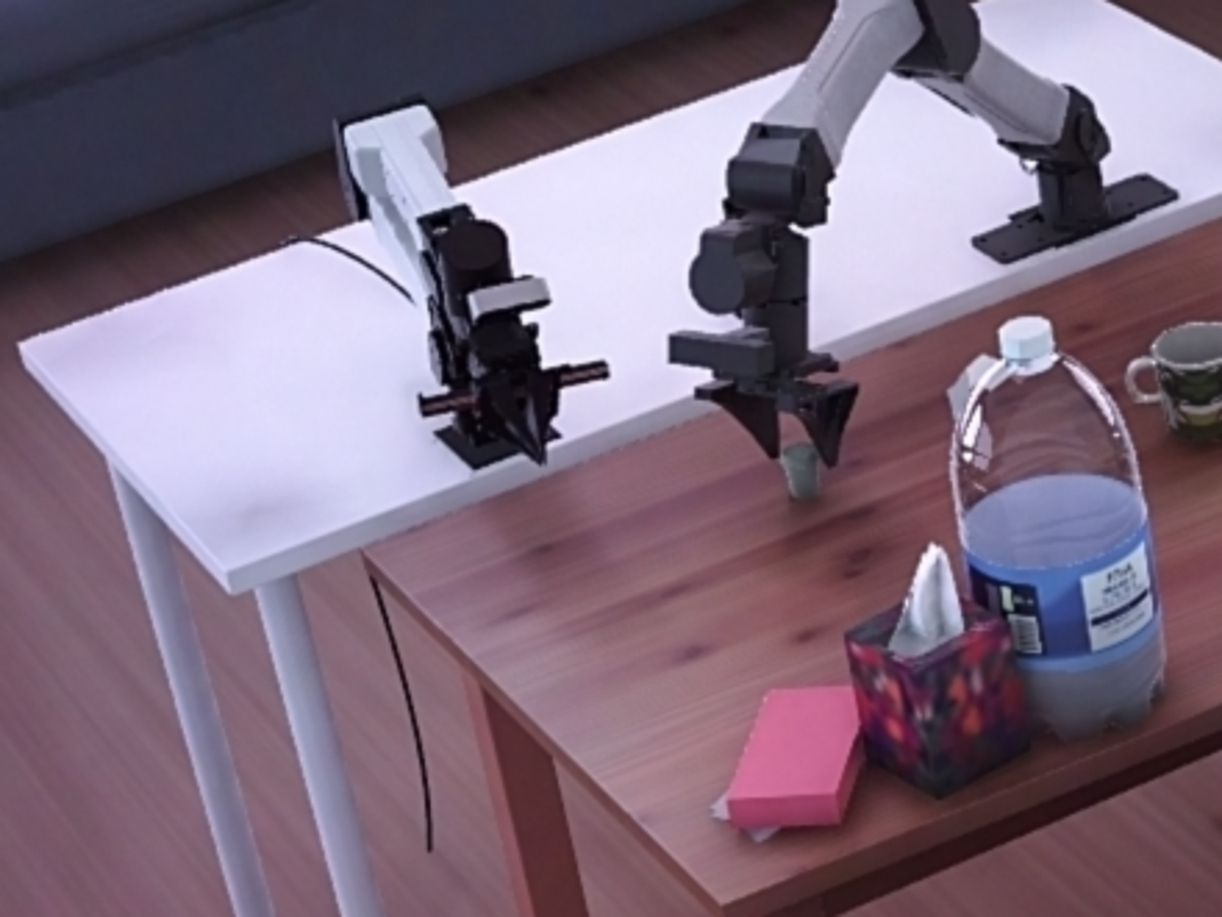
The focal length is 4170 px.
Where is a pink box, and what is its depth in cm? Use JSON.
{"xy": [806, 768], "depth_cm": 319.9}
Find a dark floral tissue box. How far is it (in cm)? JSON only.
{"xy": [915, 712], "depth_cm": 315.8}
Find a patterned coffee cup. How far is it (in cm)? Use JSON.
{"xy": [1184, 359], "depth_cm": 363.8}
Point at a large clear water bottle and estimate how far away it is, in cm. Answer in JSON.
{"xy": [1037, 540], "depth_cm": 313.4}
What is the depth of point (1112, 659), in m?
3.193
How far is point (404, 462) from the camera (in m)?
3.782
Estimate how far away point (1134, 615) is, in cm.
319.0
